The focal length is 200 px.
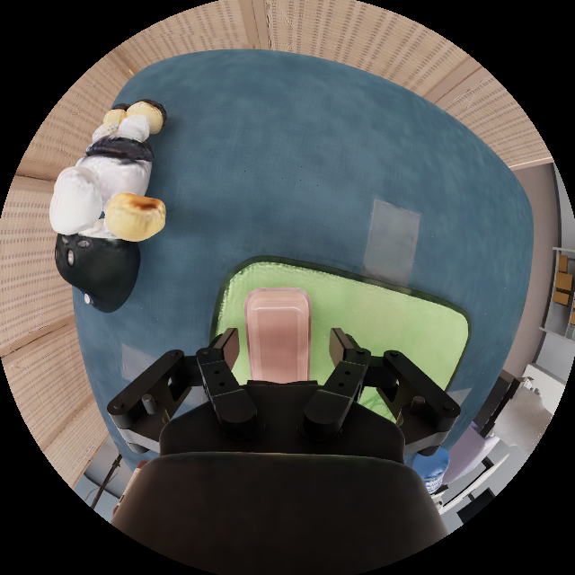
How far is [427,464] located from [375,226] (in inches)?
15.62

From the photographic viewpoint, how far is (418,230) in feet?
0.523

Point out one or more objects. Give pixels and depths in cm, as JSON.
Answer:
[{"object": "clear tape", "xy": [389, 240], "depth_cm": 16.0}, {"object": "pink case", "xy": [289, 322], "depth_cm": 13.8}]

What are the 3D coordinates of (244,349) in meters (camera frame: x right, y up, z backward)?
(-0.037, -0.053, -0.168)

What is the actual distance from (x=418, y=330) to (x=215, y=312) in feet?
0.634

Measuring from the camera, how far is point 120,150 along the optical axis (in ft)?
0.296

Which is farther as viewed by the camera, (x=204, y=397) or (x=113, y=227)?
(x=204, y=397)

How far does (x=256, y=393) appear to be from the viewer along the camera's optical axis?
0.073 metres

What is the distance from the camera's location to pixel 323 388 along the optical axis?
6.8cm

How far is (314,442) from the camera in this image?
0.159 ft

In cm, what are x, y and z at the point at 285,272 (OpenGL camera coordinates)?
(-0.2, 1.2, -15.8)

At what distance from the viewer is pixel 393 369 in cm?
8.6

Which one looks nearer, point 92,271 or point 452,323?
point 92,271

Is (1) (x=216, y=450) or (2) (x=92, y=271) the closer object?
(1) (x=216, y=450)

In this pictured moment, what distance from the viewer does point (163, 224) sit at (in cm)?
9.8

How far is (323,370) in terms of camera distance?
175mm

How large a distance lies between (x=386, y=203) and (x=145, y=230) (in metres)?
0.181

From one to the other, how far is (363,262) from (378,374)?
9.7 cm
